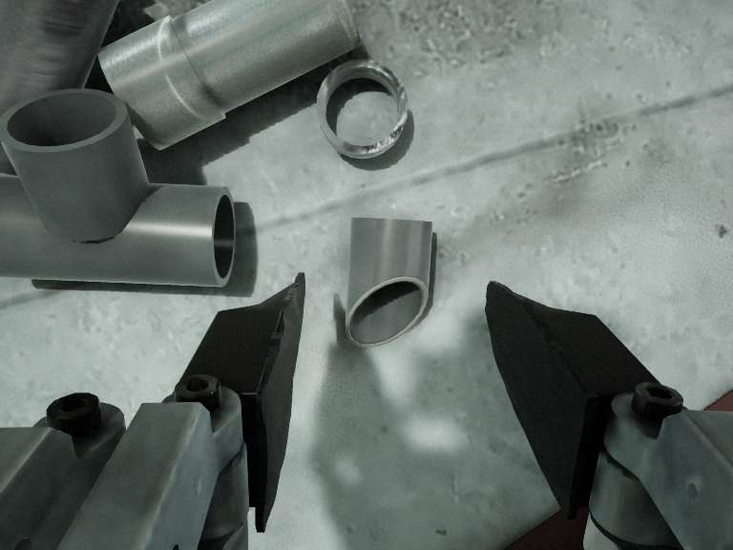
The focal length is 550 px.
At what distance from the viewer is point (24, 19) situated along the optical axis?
0.394ft

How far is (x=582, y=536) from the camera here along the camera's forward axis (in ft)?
0.553

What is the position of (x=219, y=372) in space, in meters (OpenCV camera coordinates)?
(-0.021, 0.014, 0.076)

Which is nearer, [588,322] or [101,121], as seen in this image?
[588,322]

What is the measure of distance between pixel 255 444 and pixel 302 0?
0.105 m

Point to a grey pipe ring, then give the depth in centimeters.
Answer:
[333,83], 14.9 centimeters

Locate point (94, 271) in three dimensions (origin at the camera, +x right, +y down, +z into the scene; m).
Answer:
(-0.069, -0.001, 0.138)

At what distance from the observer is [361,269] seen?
5.63 inches

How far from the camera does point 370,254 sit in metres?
0.141

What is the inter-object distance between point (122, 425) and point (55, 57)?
103 mm

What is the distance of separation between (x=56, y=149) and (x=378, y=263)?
0.076 m

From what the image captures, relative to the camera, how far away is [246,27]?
0.131 meters

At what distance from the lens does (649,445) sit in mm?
63

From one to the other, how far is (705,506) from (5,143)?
0.134 m

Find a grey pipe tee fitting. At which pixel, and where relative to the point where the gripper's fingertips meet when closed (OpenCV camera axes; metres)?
[164, 231], offset (-0.056, -0.014, 0.000)

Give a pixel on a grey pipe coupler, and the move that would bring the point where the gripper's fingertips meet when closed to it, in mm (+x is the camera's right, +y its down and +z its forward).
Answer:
(221, 42), offset (-41, -59, -2)

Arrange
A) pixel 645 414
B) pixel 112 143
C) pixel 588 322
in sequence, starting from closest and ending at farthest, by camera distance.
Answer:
pixel 645 414, pixel 588 322, pixel 112 143

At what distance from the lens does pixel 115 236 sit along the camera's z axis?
0.437ft

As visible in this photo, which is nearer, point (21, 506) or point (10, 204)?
point (21, 506)

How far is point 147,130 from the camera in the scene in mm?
135
